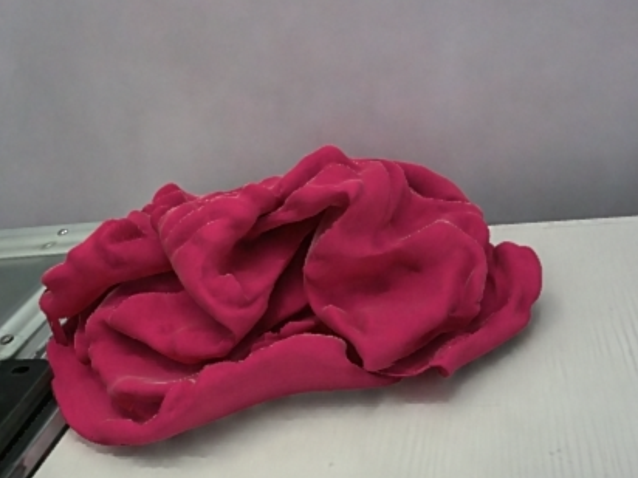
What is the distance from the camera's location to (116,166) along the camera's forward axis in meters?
0.564

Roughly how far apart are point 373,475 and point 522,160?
267mm

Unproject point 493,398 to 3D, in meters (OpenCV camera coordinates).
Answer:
(0.076, 0.070, 0.328)

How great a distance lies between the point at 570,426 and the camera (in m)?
0.306

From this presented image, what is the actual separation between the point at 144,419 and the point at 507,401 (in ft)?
0.542

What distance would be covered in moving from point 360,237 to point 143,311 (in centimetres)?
12.2

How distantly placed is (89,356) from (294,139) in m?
0.220

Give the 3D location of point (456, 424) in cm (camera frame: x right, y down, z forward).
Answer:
(5.8, 8.0, 31.7)

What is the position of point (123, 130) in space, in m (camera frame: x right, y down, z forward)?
(-0.153, -0.085, 0.546)

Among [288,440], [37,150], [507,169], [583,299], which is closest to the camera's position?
[288,440]

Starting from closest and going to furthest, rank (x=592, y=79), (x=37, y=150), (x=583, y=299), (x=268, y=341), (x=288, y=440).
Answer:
(x=288, y=440)
(x=268, y=341)
(x=583, y=299)
(x=592, y=79)
(x=37, y=150)

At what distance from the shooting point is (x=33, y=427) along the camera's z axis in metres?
0.358

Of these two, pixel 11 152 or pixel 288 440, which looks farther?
pixel 11 152

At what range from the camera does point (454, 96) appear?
0.478m

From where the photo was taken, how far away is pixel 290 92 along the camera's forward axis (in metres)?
0.501

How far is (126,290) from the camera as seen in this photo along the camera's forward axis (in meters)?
0.407

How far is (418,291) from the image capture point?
35.7 centimetres

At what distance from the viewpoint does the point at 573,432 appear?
0.992 ft

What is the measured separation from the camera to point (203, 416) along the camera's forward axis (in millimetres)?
328

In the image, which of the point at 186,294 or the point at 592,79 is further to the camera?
the point at 592,79

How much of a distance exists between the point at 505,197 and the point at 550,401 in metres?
0.211

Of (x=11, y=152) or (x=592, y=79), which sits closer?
(x=592, y=79)

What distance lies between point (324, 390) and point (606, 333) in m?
0.136
